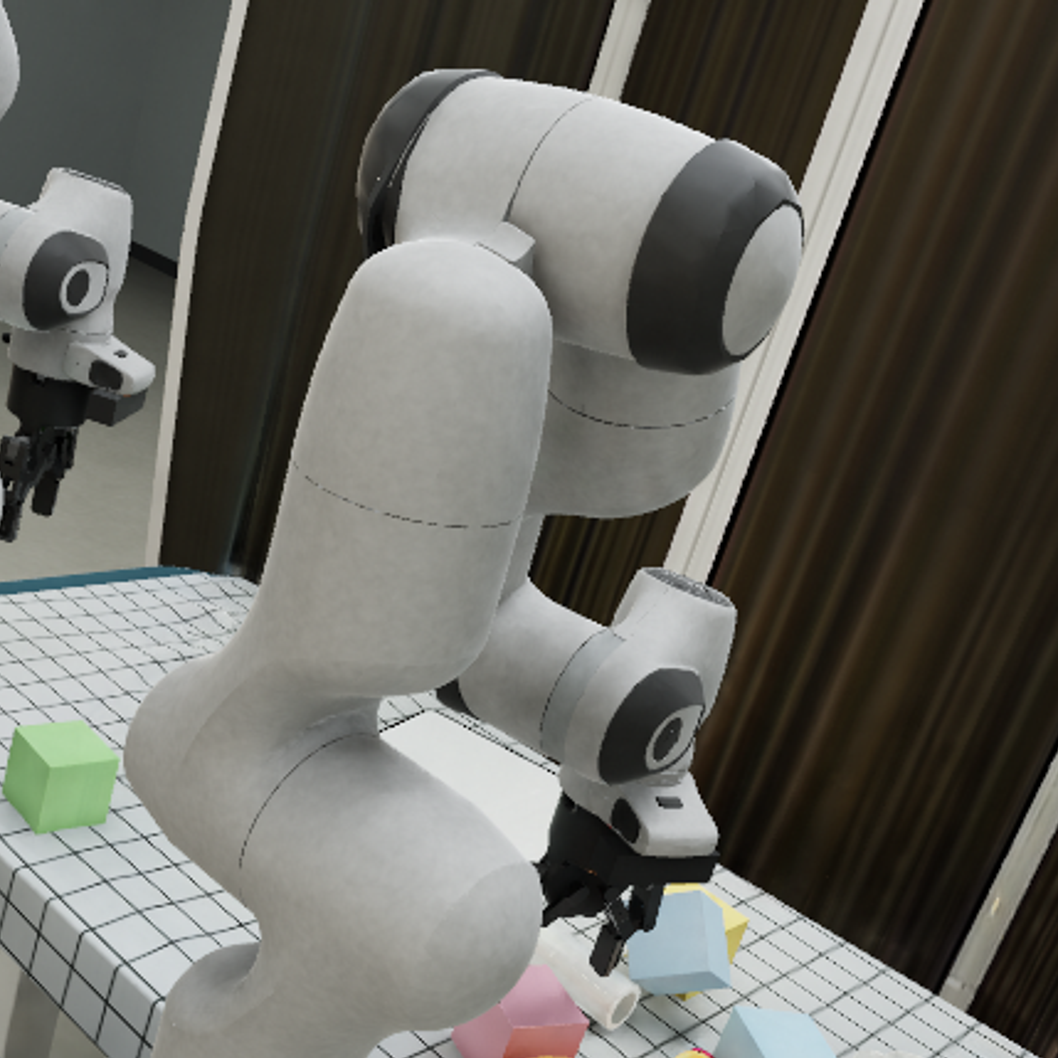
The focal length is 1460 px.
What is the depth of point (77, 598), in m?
1.79
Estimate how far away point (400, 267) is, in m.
0.61
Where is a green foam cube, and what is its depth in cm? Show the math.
Location: (60, 783)
Edge pixels: (2, 783), (117, 771)
Size in the image = √((117 - 2)² + (783 - 771)²) = 116 px
True size ≈ 11.0 cm
Distance from the camera = focal length × true size / size in the image = 1460 × 11.0 / 116 = 138.4 cm
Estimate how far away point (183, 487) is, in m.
2.29
